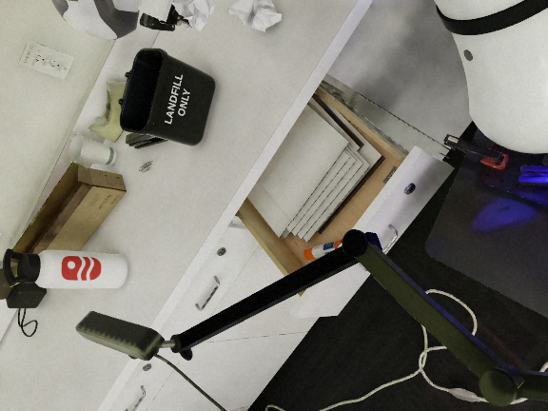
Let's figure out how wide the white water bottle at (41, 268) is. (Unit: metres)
~0.09 metres
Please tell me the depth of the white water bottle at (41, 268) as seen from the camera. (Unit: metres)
~1.11 metres
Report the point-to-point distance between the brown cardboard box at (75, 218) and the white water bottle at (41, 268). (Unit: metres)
~0.24 metres
